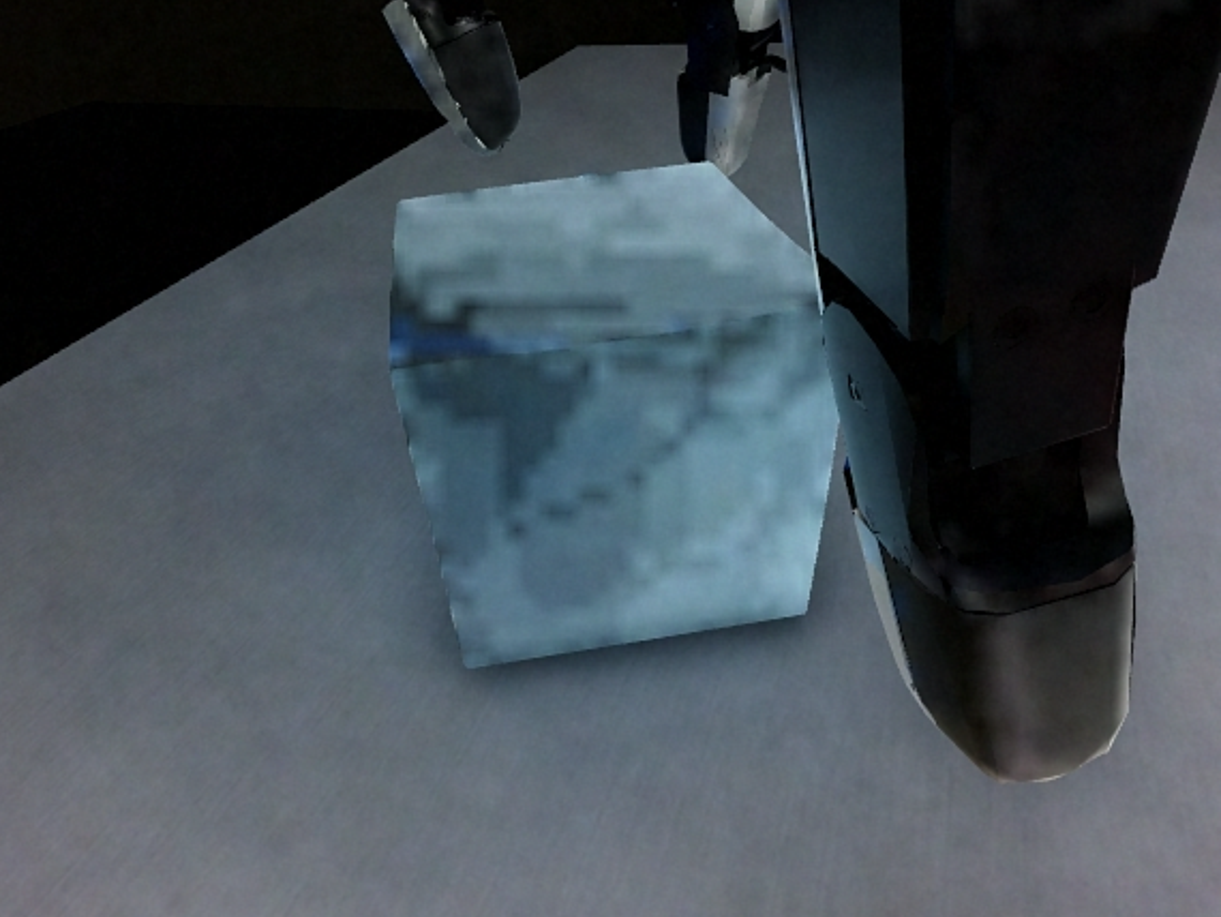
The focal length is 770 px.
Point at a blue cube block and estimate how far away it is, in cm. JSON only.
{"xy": [643, 448], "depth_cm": 10.5}
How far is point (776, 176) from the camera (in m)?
0.305
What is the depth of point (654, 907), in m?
0.097
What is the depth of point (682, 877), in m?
0.100
